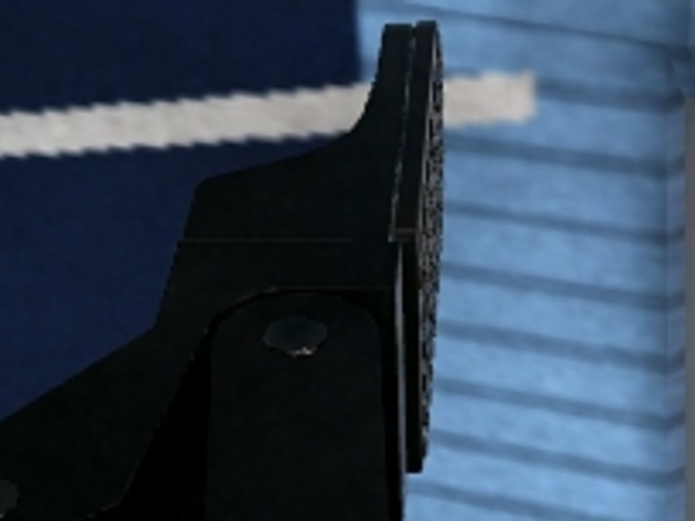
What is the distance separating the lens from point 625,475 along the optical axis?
0.655 ft

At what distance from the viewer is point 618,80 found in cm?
17.9

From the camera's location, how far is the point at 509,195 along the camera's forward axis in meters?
0.190

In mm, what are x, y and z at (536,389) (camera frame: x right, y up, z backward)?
(19, -13, -200)

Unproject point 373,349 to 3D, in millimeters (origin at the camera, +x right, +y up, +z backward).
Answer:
(2, -5, -119)

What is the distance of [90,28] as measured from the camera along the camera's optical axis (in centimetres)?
20.3

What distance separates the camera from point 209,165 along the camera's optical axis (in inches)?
8.05

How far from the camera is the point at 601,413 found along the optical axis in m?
0.197

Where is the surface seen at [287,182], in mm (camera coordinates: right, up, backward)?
(-4, 5, -136)

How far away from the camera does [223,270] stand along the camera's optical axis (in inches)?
4.99

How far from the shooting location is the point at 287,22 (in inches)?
7.55

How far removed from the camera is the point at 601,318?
192 mm
